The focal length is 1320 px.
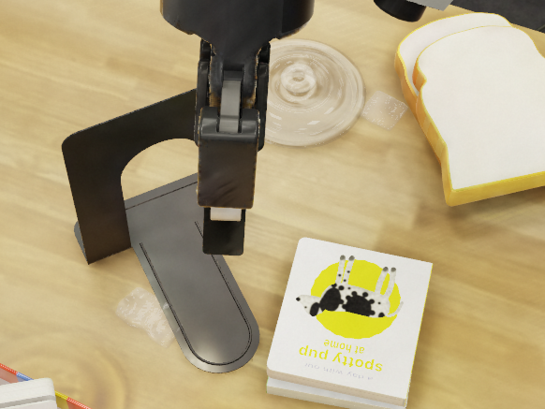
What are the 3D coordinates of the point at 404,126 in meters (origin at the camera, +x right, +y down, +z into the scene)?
(0.095, -0.056, 0.953)

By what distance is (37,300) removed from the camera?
0.878 metres

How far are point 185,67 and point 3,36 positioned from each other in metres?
0.141

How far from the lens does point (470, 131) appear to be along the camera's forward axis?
90.5 centimetres

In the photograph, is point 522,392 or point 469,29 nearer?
point 522,392

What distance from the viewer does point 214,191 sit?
0.634m

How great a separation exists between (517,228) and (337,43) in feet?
0.665

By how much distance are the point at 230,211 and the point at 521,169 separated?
0.980 ft

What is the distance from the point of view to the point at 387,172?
932 mm

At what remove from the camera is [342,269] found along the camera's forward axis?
862 mm

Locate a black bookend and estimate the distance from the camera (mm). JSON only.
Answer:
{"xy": [177, 224], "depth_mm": 907}

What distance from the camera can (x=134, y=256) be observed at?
89.6 centimetres

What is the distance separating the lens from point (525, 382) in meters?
0.847

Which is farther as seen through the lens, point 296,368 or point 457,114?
point 457,114

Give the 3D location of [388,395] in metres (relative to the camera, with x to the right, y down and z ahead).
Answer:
(0.072, 0.118, 0.815)

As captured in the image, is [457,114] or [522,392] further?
[457,114]

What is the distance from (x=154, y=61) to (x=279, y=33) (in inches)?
14.97

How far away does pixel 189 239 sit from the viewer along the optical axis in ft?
2.954

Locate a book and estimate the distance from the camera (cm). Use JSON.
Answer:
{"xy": [350, 328], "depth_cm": 83.9}
